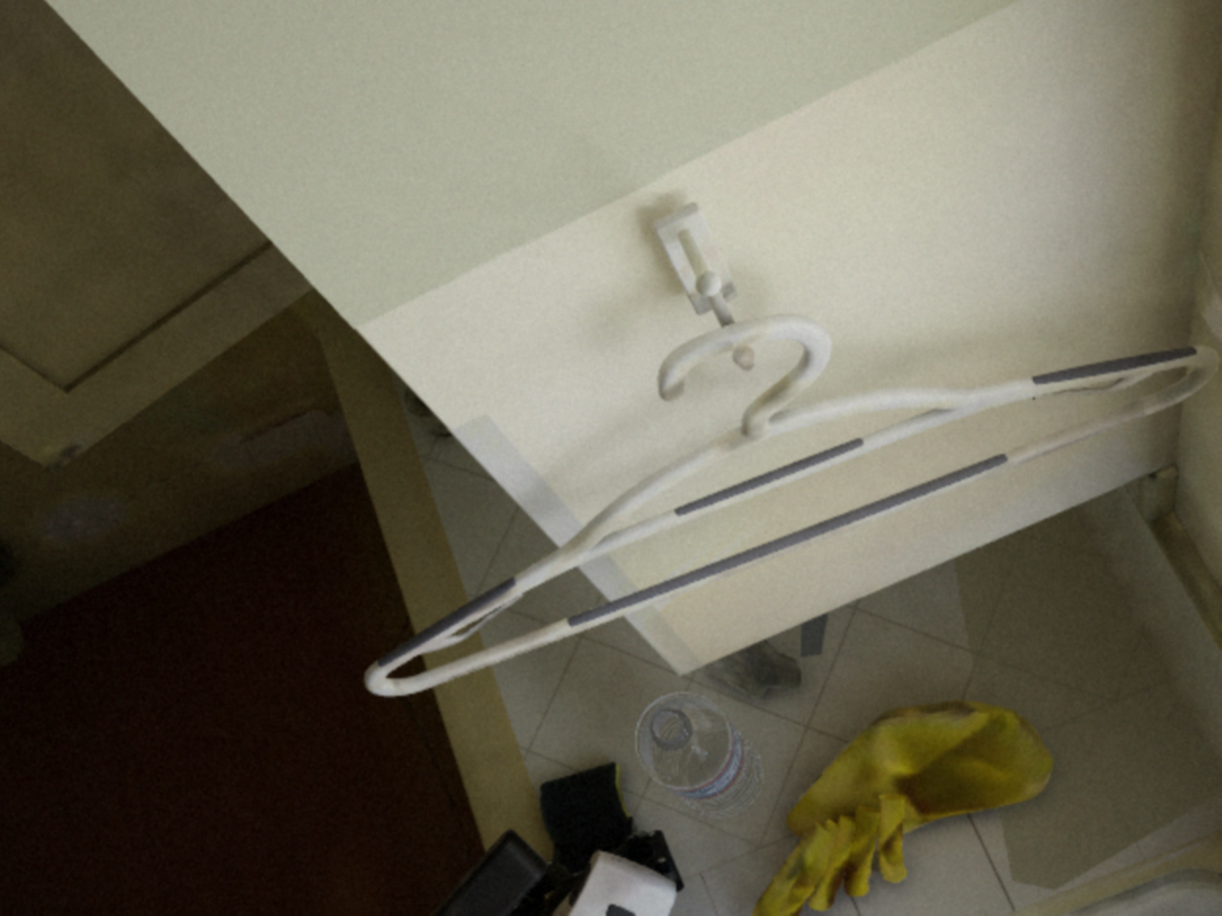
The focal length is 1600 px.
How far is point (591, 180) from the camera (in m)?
0.544
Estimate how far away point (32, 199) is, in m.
1.038
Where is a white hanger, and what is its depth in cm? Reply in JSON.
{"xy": [798, 328], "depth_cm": 60.1}
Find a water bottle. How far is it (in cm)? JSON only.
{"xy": [733, 763], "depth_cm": 122.0}
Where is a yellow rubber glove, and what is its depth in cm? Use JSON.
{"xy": [1008, 753], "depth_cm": 121.5}
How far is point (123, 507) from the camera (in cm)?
254.5
